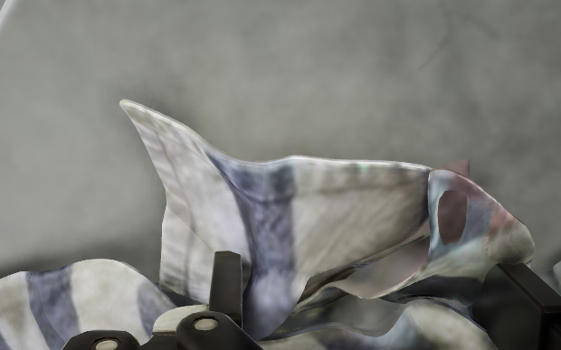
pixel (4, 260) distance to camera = 21.2 centimetres
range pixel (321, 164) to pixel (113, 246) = 11.3 centimetres
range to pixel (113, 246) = 20.7 centimetres
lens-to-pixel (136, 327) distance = 17.4 centimetres
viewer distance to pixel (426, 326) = 16.5 centimetres
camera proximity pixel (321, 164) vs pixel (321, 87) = pixel (321, 164)
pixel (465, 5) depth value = 13.4 centimetres
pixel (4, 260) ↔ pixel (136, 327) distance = 7.0 centimetres
